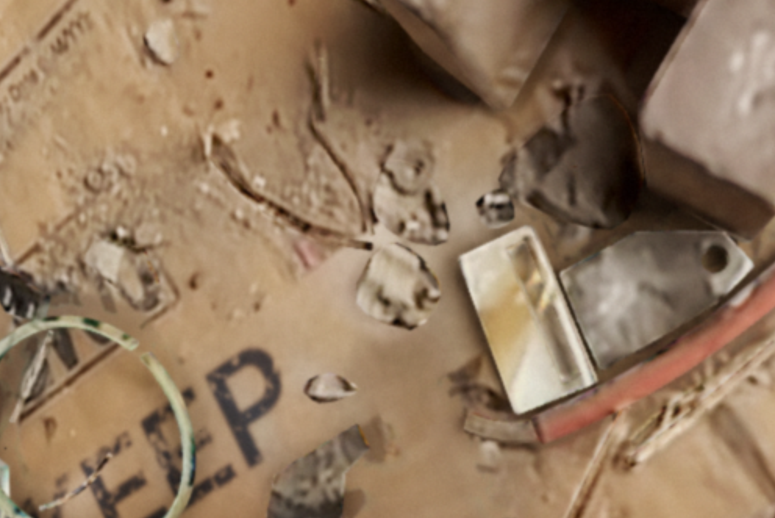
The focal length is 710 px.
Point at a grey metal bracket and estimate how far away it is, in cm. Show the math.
Pixel: (655, 265)
Edge pixels: (578, 323), (729, 236)
Span in pixels = sqrt((729 - 578)^2 + (323 - 236)^2) = 174 px
Physical span ≈ 4.0 cm
Distance from the camera = focal length * physical span / span in pixels = 710 * 4.0 / 174 = 16.3 cm
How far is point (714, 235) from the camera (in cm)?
16.9
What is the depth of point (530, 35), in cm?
17.1
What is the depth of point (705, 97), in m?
0.122
